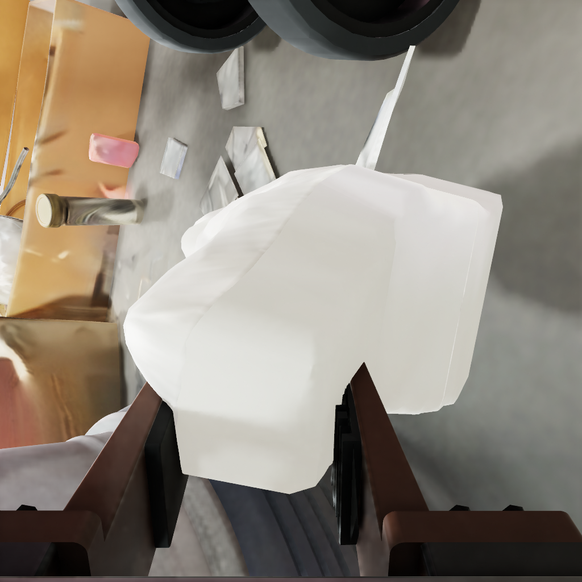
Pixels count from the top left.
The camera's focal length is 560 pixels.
[request] Let me know the depth of the grey tube at (16, 166).
[reply] Approximately 891 mm
[request] I need the depth offset of pixel (15, 425) relative to pixel (198, 42), please.
[reply] Approximately 244 mm
[request] How distant is the flat grey slab at (172, 152) from the white cloth at (231, 387)?
[reply] Approximately 734 mm
